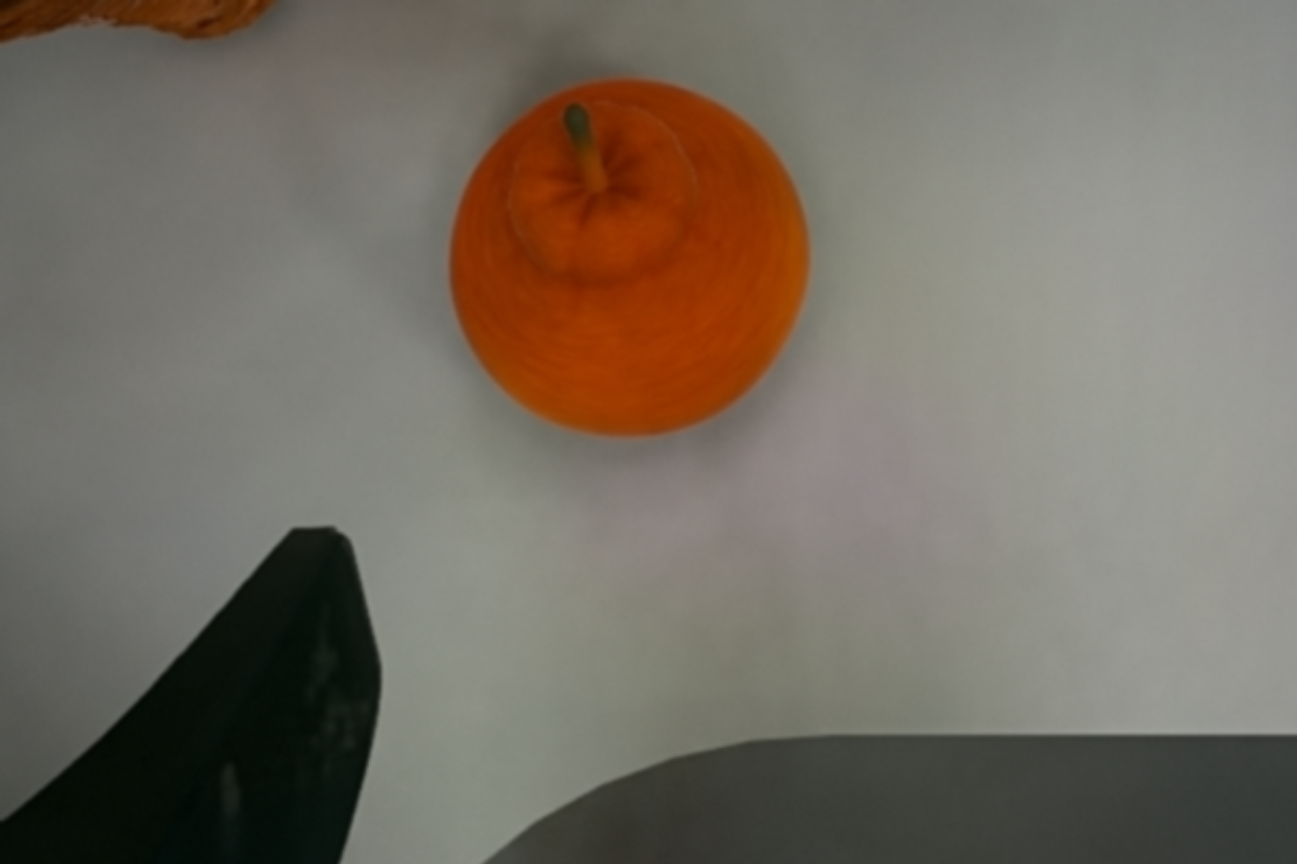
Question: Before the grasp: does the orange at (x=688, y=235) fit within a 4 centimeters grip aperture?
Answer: No

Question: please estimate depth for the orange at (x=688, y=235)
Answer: 33.5 centimeters

